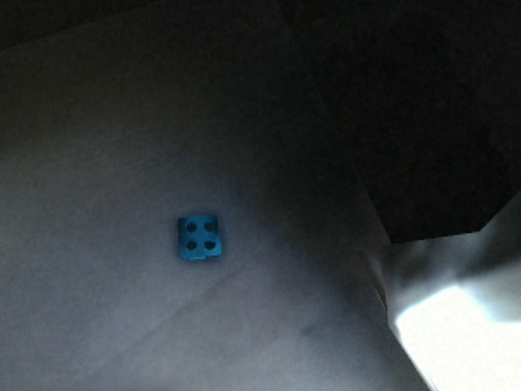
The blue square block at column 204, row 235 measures 4.4 centimeters across.
